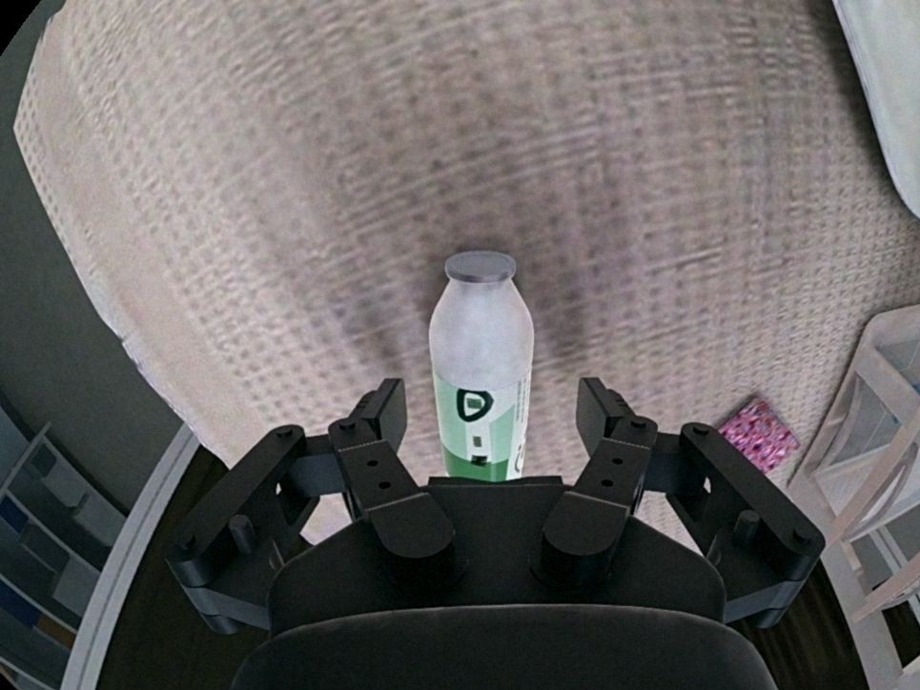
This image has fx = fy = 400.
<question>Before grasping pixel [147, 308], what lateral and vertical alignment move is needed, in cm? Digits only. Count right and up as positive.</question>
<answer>[-17.2, 4.3]</answer>
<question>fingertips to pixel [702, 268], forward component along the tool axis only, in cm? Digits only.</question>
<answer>0.8</answer>
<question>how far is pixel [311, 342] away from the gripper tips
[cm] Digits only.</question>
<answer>8.3</answer>
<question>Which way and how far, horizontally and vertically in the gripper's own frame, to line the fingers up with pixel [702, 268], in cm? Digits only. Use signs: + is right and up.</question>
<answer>[8.7, 5.4]</answer>
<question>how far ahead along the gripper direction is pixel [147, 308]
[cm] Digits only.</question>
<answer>0.7</answer>
